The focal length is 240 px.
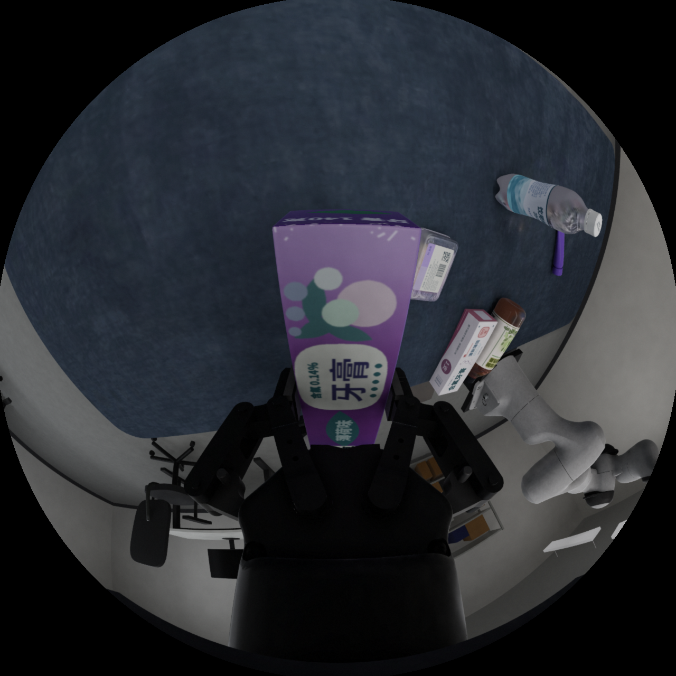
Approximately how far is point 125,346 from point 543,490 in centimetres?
85.8

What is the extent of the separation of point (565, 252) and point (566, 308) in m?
0.282

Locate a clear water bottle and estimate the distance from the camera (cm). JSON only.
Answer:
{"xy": [559, 215], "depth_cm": 16.1}

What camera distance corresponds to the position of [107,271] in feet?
0.597

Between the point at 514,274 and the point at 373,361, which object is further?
the point at 514,274

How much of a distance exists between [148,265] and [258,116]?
0.201m

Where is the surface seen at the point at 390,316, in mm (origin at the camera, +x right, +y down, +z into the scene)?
(22, -9, 98)

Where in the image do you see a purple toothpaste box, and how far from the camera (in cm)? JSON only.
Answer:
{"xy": [351, 316], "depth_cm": 9.8}

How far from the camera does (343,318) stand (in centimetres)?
9.9

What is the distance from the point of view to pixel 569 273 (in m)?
0.422

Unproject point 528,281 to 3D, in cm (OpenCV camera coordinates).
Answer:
(41.5, -12.4, 38.6)

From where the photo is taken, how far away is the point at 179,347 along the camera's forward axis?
0.280 meters

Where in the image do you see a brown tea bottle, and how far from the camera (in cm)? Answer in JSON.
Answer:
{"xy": [507, 318], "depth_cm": 35.6}

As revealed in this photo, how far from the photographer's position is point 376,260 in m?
0.082

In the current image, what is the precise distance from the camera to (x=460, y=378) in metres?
0.442

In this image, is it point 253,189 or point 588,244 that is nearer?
point 253,189

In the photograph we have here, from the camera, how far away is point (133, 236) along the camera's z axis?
0.175 m

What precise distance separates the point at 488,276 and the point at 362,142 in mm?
304

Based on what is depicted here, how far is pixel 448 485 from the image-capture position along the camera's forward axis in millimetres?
83

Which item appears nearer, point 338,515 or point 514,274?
point 338,515
